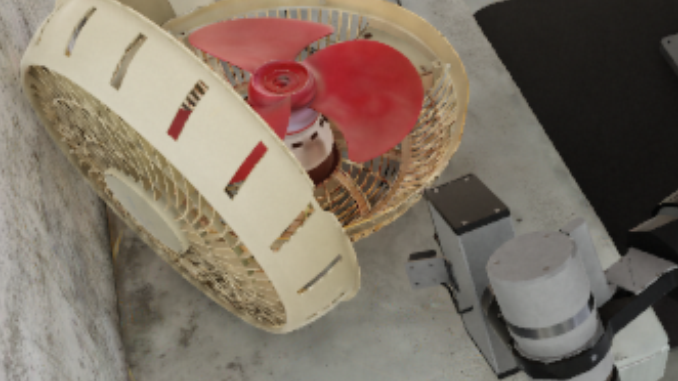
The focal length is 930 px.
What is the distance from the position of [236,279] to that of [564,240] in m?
0.373

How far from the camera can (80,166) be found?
98.9 centimetres

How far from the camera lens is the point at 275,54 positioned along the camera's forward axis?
40.86 inches

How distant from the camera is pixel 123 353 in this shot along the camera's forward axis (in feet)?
3.220

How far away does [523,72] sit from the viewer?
50.43 inches

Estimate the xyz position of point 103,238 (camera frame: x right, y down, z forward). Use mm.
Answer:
(-267, 54, 1061)

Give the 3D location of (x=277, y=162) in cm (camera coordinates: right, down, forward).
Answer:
(-4.7, -2.1, 71.8)

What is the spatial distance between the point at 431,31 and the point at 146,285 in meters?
0.432

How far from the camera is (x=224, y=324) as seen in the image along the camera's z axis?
993 millimetres

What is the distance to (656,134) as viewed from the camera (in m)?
1.173

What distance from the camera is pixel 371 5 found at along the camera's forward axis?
3.656 ft

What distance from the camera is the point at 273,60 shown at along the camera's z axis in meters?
1.000

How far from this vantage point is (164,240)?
0.874 meters

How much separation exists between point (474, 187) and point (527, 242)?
0.172 metres

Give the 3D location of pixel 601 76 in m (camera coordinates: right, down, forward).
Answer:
(0.356, -0.154, 1.254)
